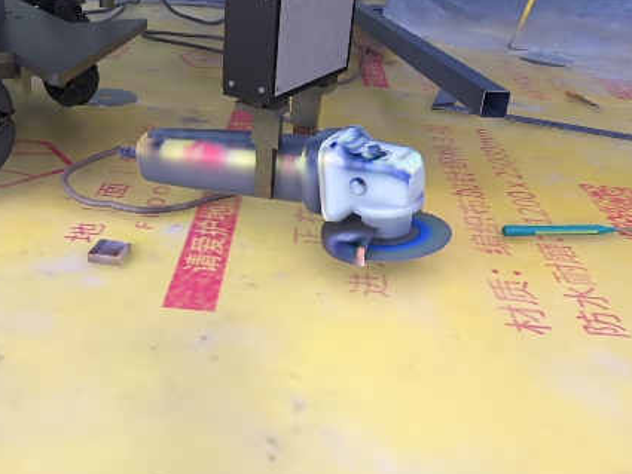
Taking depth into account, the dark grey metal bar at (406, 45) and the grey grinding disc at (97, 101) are 43.6 centimeters apart.
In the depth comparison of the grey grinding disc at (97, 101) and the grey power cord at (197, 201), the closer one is the grey power cord.
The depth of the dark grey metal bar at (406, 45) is 102.1 centimeters.
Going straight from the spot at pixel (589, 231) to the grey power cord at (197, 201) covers 38.6 centimeters.
